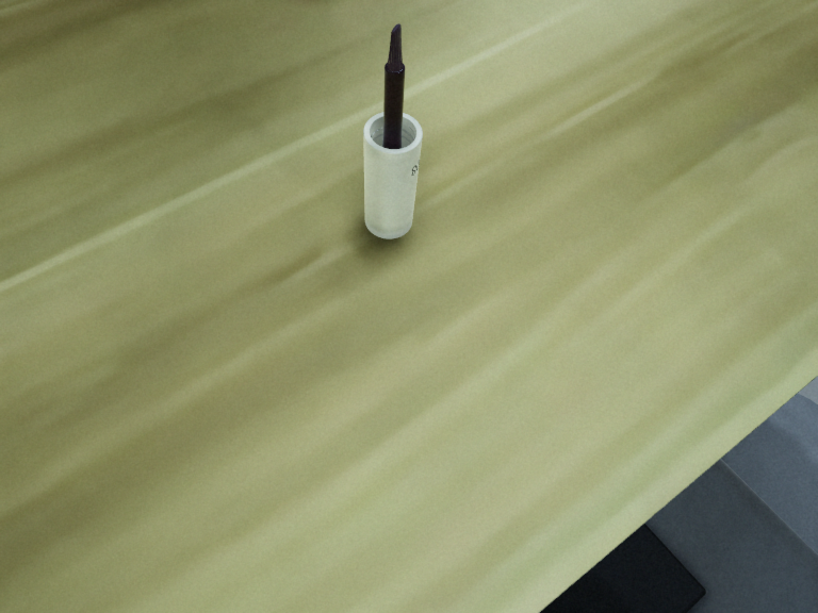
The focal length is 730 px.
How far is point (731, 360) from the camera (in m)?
0.223
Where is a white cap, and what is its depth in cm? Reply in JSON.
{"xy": [394, 188], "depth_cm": 21.8}
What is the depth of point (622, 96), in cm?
28.2
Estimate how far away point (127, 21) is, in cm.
28.9
